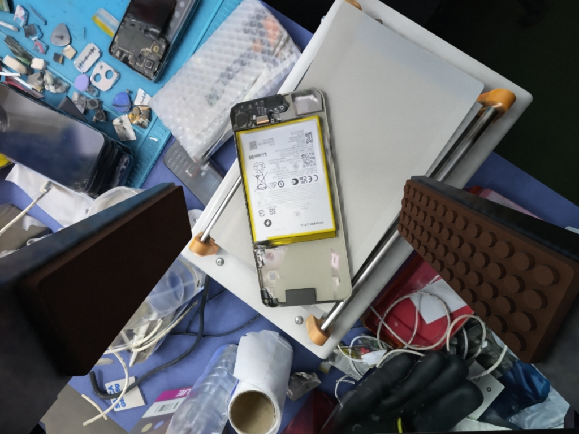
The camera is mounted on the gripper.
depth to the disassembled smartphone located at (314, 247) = 7.7 inches
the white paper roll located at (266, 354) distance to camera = 10.8 inches
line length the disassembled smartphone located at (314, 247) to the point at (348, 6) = 7.1 inches
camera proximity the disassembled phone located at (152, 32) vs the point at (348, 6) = The point at (348, 6)
